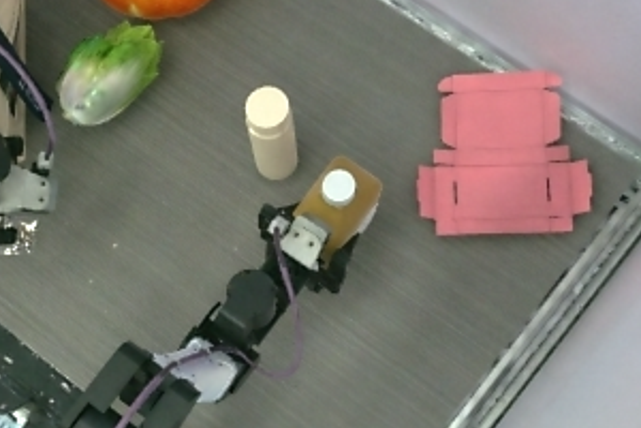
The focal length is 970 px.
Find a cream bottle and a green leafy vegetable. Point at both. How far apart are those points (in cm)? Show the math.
Cream bottle: at (268, 153), depth ≈ 127.0 cm
Green leafy vegetable: at (105, 65), depth ≈ 134.0 cm
Offset across the image ≈ 25.7 cm
Depth offset = 134.0 − 127.0 = 7.0 cm
Distance = √(offset across the image² + depth offset²) = √(25.7² + 7.0²) = 26.6 cm
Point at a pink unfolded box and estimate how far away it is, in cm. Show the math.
Position in the image: (505, 110)
Opposite edges: (501, 72), (505, 233)
Apparent size = √((505 − 501)² + (233 − 72)²) = 161 px
Actual size ≈ 22.6 cm
Depth = focal length × actual size / apparent size = 970 × 22.6 / 161 = 136.2 cm
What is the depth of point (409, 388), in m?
1.31
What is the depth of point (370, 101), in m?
1.38
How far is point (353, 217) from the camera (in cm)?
116.1
